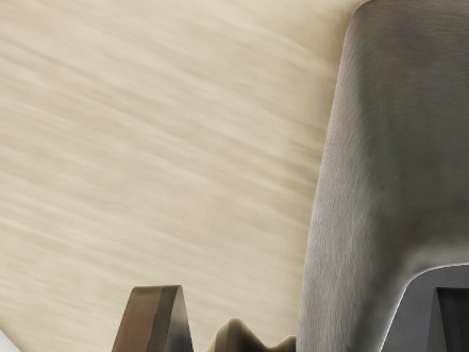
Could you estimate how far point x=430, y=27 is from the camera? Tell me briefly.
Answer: About 11.1 cm from the camera.
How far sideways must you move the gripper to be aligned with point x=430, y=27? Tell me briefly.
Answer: That's 2.0 cm to the right.
